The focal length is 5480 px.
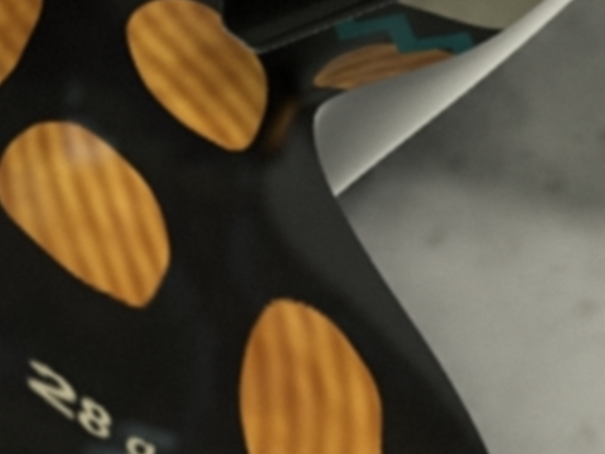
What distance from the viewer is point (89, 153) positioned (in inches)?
29.45

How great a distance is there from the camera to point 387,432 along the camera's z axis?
740 millimetres

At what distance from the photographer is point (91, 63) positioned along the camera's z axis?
75.1 cm

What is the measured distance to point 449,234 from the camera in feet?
2.601

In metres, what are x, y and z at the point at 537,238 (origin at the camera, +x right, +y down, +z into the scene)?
(0.034, 0.002, 0.792)

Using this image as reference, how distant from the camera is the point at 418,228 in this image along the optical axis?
2.603ft

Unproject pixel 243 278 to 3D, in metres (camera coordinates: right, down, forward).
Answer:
(-0.008, 0.007, 0.743)

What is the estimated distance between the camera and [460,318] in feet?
2.572

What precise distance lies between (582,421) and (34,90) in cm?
9.1

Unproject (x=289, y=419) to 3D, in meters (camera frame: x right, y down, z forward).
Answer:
(-0.002, 0.026, 0.744)

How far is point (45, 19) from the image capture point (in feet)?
2.493

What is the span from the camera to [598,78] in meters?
0.810

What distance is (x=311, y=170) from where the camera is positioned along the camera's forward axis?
2.397ft

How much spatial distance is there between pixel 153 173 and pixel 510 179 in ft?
0.244
